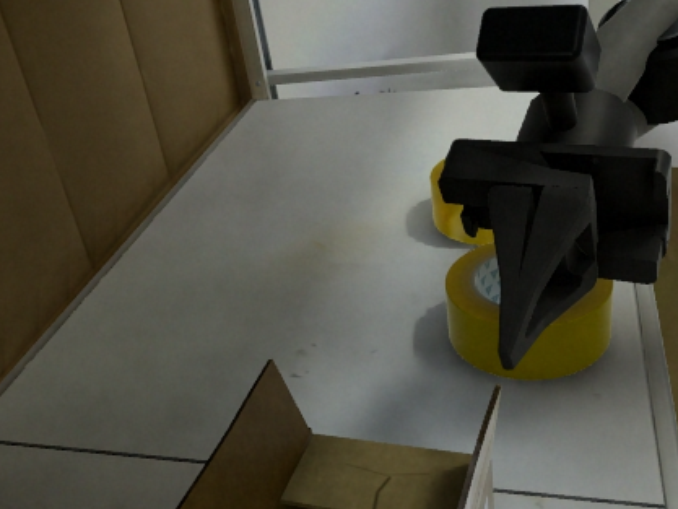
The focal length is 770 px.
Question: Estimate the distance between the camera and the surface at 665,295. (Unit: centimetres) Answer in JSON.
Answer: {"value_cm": 109.1}

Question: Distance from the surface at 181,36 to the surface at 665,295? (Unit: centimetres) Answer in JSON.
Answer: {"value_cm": 75.1}

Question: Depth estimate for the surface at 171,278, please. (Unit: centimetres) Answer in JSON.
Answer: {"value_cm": 73.3}

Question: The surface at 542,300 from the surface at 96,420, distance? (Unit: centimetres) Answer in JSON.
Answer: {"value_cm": 35.8}

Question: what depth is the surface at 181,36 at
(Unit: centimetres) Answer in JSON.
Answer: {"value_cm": 100.5}

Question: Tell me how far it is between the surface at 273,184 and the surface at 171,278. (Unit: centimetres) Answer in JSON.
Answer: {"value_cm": 20.2}

